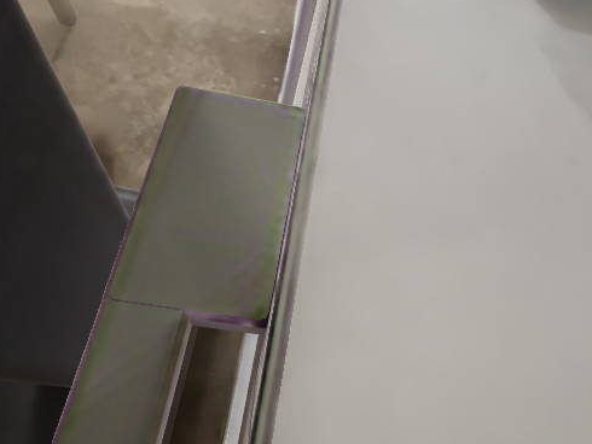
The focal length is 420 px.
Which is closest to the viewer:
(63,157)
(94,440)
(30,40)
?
(94,440)

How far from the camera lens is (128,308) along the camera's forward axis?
0.404 ft

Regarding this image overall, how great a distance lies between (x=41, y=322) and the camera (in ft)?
0.912

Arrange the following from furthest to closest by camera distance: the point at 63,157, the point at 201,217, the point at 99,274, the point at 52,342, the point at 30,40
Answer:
the point at 99,274 → the point at 52,342 → the point at 63,157 → the point at 30,40 → the point at 201,217

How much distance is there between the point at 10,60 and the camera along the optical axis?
0.195m

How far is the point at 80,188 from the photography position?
294 millimetres

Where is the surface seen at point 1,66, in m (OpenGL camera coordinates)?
(-0.133, 0.070, -0.190)

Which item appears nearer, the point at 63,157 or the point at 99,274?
the point at 63,157

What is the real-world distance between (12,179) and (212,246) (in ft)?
0.480

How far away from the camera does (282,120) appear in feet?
0.517

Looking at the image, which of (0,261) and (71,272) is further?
(71,272)

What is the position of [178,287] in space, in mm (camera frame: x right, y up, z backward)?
(-36, -20, -127)

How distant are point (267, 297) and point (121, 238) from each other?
315 millimetres

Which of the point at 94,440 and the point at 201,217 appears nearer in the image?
the point at 94,440

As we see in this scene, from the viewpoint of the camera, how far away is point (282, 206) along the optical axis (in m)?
0.144

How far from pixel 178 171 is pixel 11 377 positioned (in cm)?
24.2

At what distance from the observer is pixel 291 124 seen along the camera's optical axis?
15.7 centimetres

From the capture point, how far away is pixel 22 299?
0.814 feet

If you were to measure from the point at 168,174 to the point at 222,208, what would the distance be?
0.072 feet

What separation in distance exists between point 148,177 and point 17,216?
13.3cm

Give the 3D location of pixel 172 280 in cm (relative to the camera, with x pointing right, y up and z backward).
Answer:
(-3.8, -1.8, -12.8)

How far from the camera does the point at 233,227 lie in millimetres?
138

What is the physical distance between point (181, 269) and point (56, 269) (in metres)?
0.199
